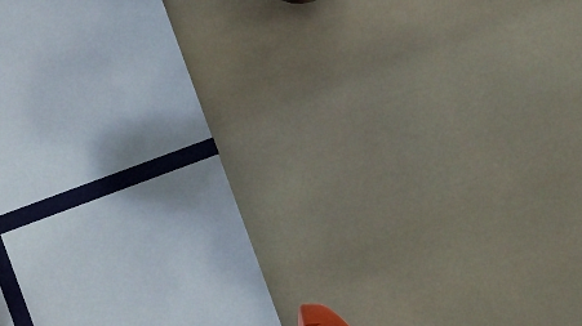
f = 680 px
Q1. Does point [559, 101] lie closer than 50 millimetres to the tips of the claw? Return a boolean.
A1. False

